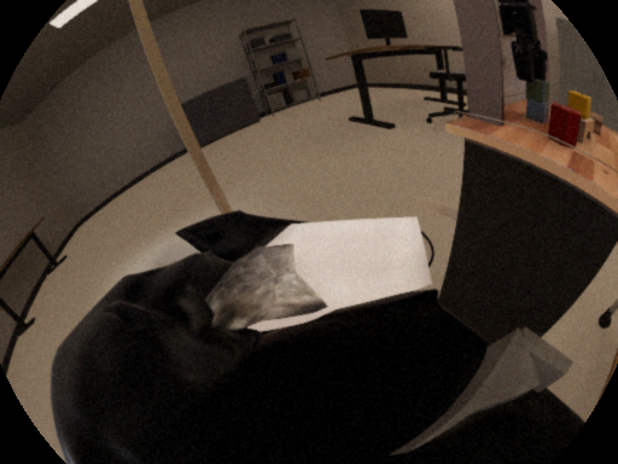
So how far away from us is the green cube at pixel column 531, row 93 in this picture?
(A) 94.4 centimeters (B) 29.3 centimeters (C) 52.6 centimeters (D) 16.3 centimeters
(D) 16.3 centimeters
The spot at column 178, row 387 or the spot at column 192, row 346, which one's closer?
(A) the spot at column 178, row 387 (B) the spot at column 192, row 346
(A) the spot at column 178, row 387
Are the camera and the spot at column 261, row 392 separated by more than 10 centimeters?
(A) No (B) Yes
(A) No
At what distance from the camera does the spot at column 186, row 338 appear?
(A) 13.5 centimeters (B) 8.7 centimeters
(B) 8.7 centimeters
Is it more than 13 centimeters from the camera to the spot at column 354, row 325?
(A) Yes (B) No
(B) No
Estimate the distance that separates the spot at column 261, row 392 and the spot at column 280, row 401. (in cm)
0.8 centimeters.
